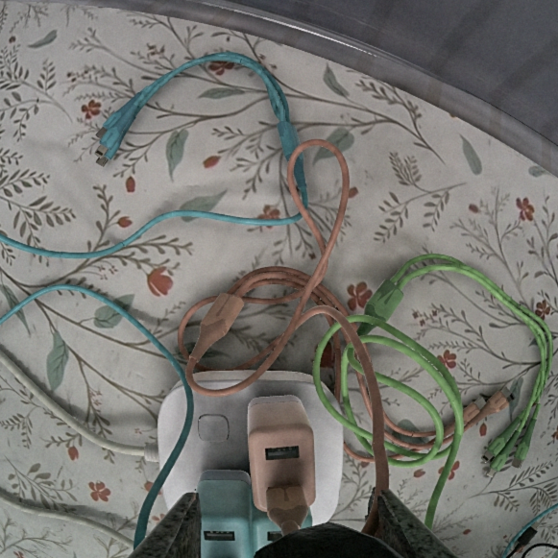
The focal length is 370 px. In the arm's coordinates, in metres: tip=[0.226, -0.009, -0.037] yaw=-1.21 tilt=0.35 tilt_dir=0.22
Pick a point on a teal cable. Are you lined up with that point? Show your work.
Teal cable: pixel (157, 344)
Going straight down, the gripper lands at: (274, 440)
Offset right in the picture ~ -0.061 m
Offset up in the picture ~ 0.028 m
Picture right, in the arm's axes = (cos(yaw), sin(yaw)) = (cos(-1.21), sin(-1.21)) = (0.353, -0.936)
Picture up, in the arm's axes = (-sin(yaw), cos(yaw)) = (0.936, 0.353)
Move = offset right * picture right + offset up * picture up = -0.061 * (0.353, -0.936) + 0.028 * (0.936, 0.353) = (0.005, 0.067) m
Target = tip + move = (0.226, -0.009) + (0.005, 0.067) = (0.231, 0.058) m
Distance to move = sqrt(0.005**2 + 0.067**2) = 0.067 m
Lined up (within 0.02 m)? 0.067 >= 0.02, so no
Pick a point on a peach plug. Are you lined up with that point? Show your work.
Peach plug: pixel (274, 427)
Going straight down, the gripper lands at: (274, 440)
Offset right in the picture ~ 0.000 m
Offset up in the picture ~ 0.005 m
Picture right, in the arm's axes = (cos(yaw), sin(yaw)) = (cos(-1.21), sin(-1.21)) = (0.353, -0.936)
Picture up, in the arm's axes = (-sin(yaw), cos(yaw)) = (0.936, 0.353)
Move = offset right * picture right + offset up * picture up = 0.000 * (0.353, -0.936) + 0.005 * (0.936, 0.353) = (0.005, 0.002) m
Target = tip + move = (0.226, -0.009) + (0.005, 0.002) = (0.231, -0.007) m
Distance to move = sqrt(0.005**2 + 0.002**2) = 0.005 m
Lined up (within 0.02 m)? 0.005 < 0.02, so yes
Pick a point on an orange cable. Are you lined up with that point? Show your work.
Orange cable: pixel (224, 307)
Going straight down, the gripper lands at: (274, 440)
Offset right in the picture ~ -0.023 m
Offset up in the picture ~ 0.049 m
Picture right, in the arm's axes = (cos(yaw), sin(yaw)) = (cos(-1.21), sin(-1.21)) = (0.353, -0.936)
Picture up, in the arm's axes = (-sin(yaw), cos(yaw)) = (0.936, 0.353)
Move = offset right * picture right + offset up * picture up = -0.023 * (0.353, -0.936) + 0.049 * (0.936, 0.353) = (0.038, 0.039) m
Target = tip + move = (0.226, -0.009) + (0.038, 0.039) = (0.264, 0.030) m
Distance to move = sqrt(0.038**2 + 0.039**2) = 0.054 m
Lined up (within 0.02 m)? 0.054 >= 0.02, so no
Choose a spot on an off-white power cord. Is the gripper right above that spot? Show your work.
Off-white power cord: pixel (74, 518)
Going straight down, the gripper lands at: (274, 440)
Offset right in the picture ~ -0.131 m
Offset up in the picture ~ -0.101 m
Picture right, in the arm's axes = (cos(yaw), sin(yaw)) = (cos(-1.21), sin(-1.21)) = (0.353, -0.936)
Picture up, in the arm's axes = (-sin(yaw), cos(yaw)) = (0.936, 0.353)
Move = offset right * picture right + offset up * picture up = -0.131 * (0.353, -0.936) + (-0.101) * (0.936, 0.353) = (-0.141, 0.087) m
Target = tip + move = (0.226, -0.009) + (-0.141, 0.087) = (0.085, 0.078) m
Distance to move = sqrt((-0.141)**2 + 0.087**2) = 0.166 m
Lined up (within 0.02 m)? 0.166 >= 0.02, so no
